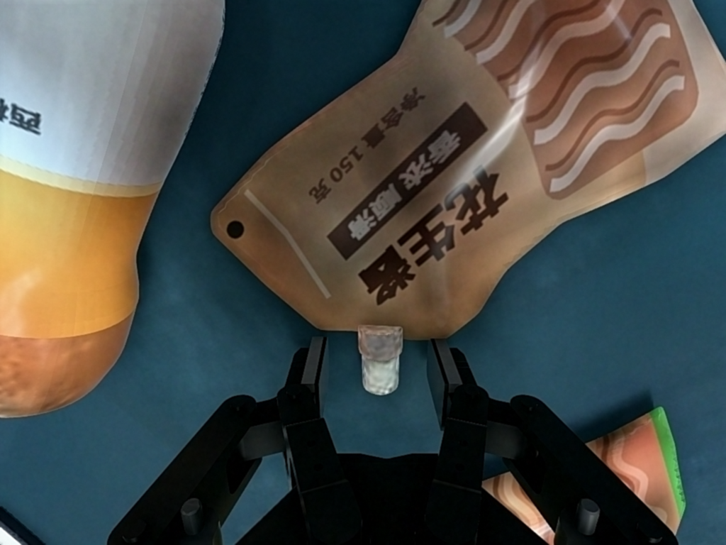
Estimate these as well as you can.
> Quick one: depth of the brown spout pouch located at (x=316, y=216)?
approximately 6.5 inches
> Which of these two is further from the camera: point (x=32, y=537), point (x=57, y=330)?
point (x=32, y=537)
> What's the range from the camera to point (x=80, y=310)?
approximately 5.5 inches
